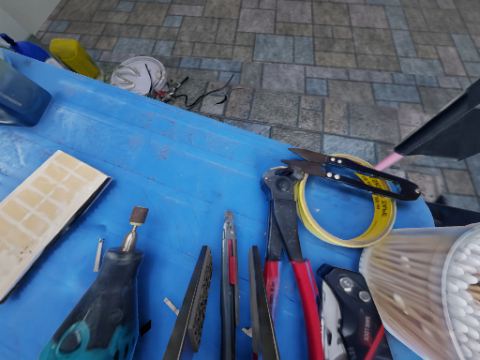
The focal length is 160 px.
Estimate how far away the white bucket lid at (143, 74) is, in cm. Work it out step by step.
Actual size ~ 26.4 cm
Edge pixels: (119, 67), (169, 83)
Size in pixels = sqrt((169 - 119)**2 + (83 - 67)**2) = 52 px
Depth = focal length * actual size / size in pixels = 160 * 26.4 / 52 = 81.2 cm
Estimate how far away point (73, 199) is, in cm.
15.1
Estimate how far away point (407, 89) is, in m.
0.834
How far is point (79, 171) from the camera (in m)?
0.160
